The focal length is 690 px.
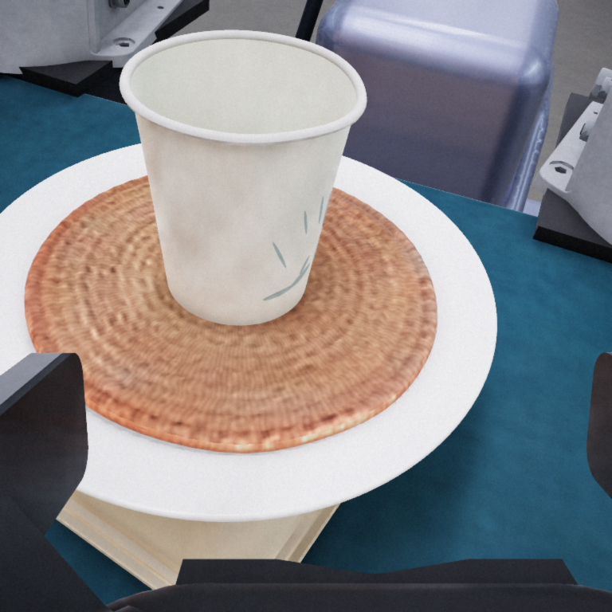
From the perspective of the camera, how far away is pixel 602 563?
0.276 m

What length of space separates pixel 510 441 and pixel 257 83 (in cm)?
19.2

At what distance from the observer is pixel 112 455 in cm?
20.7

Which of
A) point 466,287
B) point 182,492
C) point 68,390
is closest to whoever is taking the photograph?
point 68,390

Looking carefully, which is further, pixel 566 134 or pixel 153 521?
pixel 566 134

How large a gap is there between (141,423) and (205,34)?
0.427 ft

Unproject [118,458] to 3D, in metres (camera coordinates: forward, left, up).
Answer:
(0.207, 0.056, -0.046)

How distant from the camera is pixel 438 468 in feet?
0.984

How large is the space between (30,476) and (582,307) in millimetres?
352

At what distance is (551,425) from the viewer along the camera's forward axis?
0.324m

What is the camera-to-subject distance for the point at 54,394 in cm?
10.2

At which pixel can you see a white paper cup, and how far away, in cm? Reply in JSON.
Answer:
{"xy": [223, 183], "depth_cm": 20.0}

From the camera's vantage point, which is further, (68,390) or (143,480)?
(143,480)

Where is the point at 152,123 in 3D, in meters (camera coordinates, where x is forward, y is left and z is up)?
(0.196, 0.044, 0.052)

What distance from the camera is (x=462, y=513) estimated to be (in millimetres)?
285

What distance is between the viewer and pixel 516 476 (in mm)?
301

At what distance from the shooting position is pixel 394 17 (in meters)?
0.588
